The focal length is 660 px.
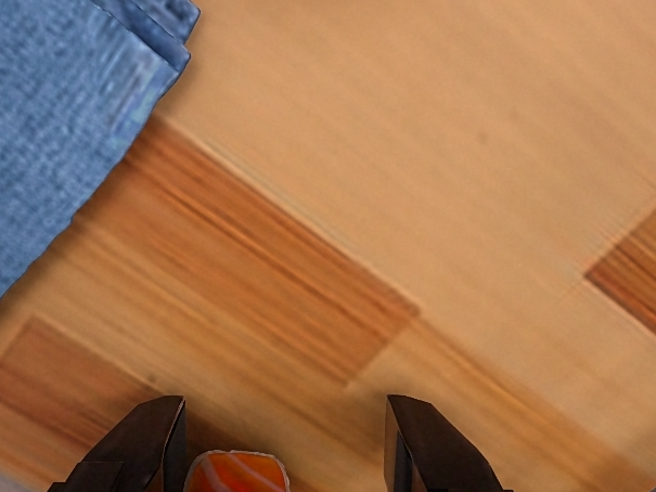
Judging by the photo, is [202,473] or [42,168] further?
[202,473]

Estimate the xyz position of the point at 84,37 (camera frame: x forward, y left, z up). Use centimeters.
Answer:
(13.0, 4.9, 4.2)

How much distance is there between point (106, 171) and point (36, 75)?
24mm

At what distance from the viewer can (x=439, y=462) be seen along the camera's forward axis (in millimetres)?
137

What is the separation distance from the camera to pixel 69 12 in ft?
0.420

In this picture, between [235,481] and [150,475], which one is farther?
[235,481]

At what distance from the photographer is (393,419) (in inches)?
6.40

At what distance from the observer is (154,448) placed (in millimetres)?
142

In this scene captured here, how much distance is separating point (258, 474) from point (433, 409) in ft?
0.157

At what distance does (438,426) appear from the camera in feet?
0.504

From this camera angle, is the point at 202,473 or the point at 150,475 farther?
the point at 202,473

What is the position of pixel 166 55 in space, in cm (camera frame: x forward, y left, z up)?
(13.4, 3.3, 3.9)

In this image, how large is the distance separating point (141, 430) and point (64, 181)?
5.8 cm

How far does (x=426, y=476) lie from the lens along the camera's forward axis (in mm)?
131

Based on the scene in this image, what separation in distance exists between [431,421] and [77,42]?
0.371 ft

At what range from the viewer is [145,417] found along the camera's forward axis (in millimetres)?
157

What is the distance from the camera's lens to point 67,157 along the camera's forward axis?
141mm

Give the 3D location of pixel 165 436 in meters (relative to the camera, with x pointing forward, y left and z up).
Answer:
(0.147, 0.036, -0.042)

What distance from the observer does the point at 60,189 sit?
14.3 cm

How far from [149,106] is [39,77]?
0.023 meters

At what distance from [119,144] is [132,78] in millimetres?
15
